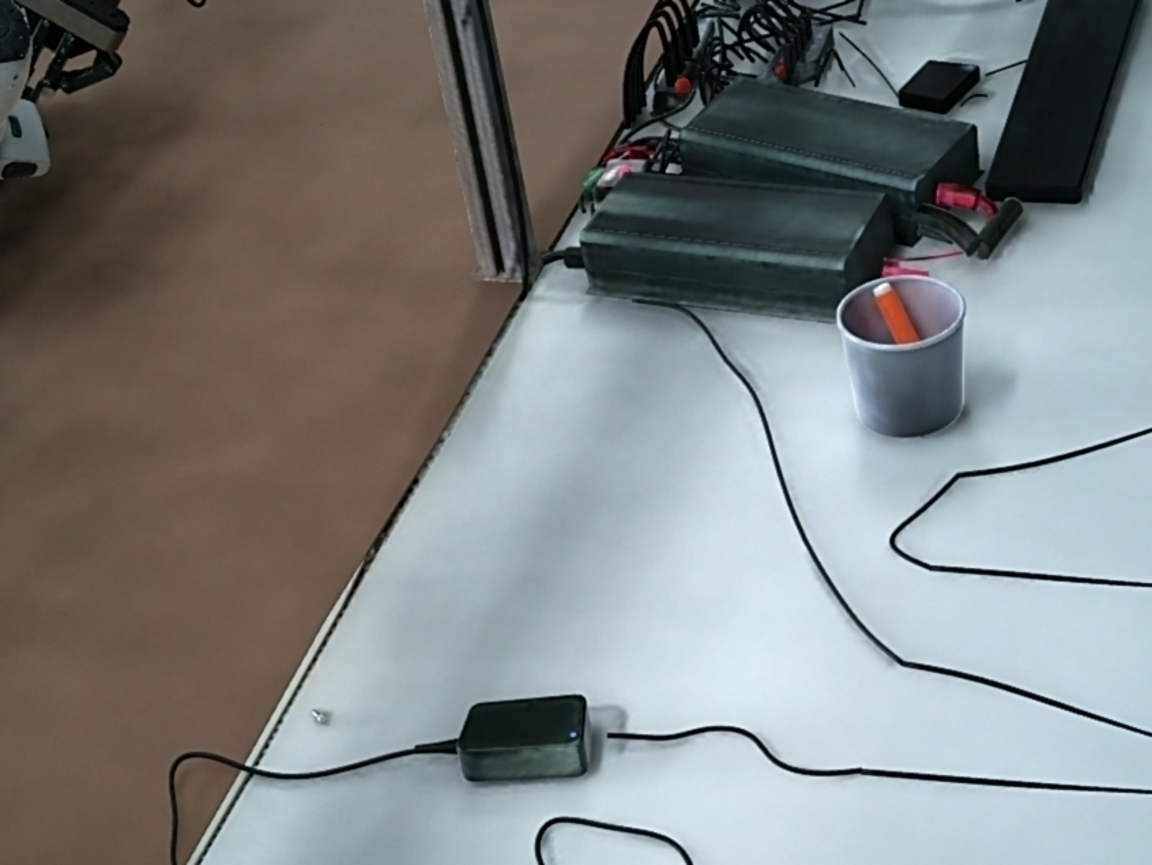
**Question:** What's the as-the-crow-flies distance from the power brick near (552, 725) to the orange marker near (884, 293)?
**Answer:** I'd say 47 cm.

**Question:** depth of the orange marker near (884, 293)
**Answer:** Depth: 206 cm.

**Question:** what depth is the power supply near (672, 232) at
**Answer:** Roughly 223 cm.

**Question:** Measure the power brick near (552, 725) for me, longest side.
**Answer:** That's around 9 cm.

